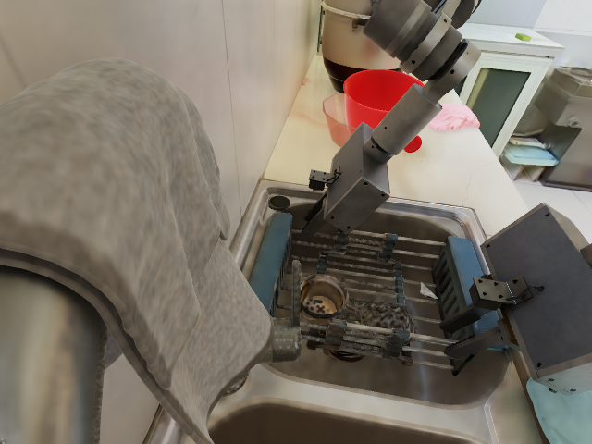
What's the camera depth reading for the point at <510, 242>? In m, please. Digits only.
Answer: 0.351
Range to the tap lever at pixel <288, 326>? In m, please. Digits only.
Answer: 0.304
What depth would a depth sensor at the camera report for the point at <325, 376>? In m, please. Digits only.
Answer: 0.523
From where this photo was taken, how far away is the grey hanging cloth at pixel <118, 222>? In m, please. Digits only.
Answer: 0.054
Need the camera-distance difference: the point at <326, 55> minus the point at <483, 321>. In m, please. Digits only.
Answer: 0.516
